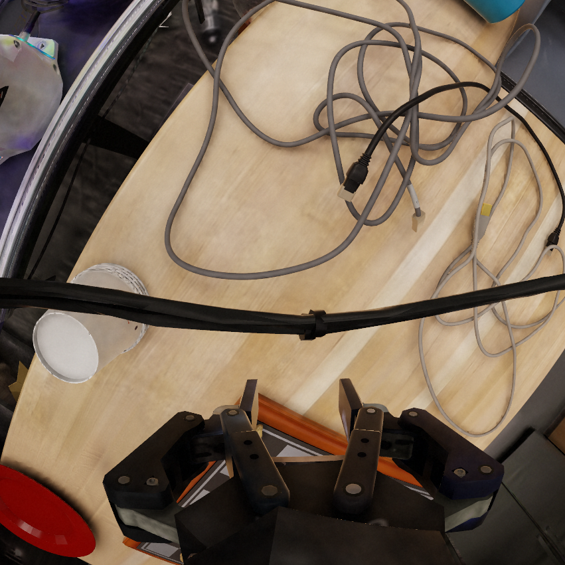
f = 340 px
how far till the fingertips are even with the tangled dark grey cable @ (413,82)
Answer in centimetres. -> approx. 5.7cm
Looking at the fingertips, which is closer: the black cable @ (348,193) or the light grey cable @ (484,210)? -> the black cable
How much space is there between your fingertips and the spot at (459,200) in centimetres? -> approx. 26.2cm
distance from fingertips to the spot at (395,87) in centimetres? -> approx. 28.6cm
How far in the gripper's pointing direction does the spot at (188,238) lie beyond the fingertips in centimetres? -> approx. 12.3cm
